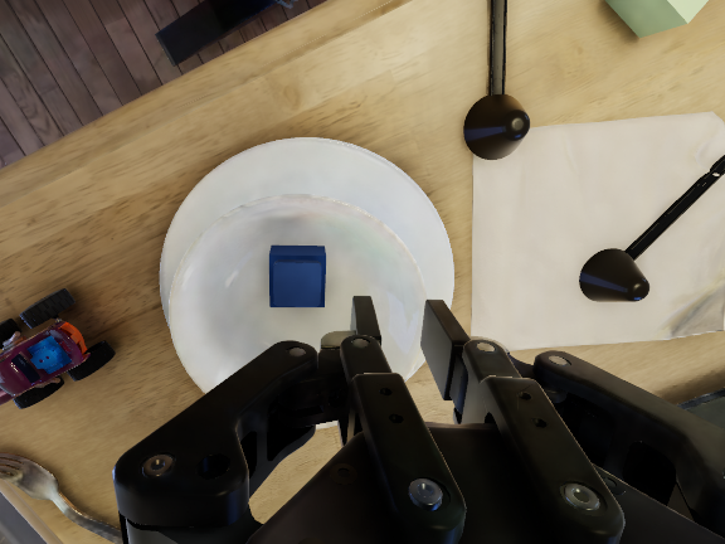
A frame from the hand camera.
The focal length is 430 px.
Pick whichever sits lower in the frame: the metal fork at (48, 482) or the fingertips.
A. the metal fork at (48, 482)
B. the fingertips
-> A. the metal fork at (48, 482)
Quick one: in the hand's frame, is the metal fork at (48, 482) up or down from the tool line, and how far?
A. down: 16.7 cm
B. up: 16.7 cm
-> A. down: 16.7 cm
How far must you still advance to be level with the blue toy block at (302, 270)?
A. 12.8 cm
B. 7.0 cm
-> B. 7.0 cm
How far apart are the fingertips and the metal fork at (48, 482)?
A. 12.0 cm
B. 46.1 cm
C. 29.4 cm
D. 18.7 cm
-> C. 29.4 cm
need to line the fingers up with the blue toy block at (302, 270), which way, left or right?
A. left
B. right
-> A. left
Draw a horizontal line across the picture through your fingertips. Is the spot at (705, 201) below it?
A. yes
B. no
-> B. no
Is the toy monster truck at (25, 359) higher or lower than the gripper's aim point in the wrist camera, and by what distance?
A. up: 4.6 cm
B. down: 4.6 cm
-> B. down: 4.6 cm
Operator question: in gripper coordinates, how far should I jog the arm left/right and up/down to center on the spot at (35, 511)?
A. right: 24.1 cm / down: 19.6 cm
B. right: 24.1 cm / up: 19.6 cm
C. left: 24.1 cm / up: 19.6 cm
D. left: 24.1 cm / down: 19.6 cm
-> D. left: 24.1 cm / down: 19.6 cm
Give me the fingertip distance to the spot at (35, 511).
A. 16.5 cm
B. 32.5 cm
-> B. 32.5 cm
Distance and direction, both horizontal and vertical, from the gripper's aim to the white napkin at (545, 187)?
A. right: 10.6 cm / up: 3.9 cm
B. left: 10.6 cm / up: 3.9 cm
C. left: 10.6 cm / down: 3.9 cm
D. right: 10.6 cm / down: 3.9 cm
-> A. right: 10.6 cm / up: 3.9 cm
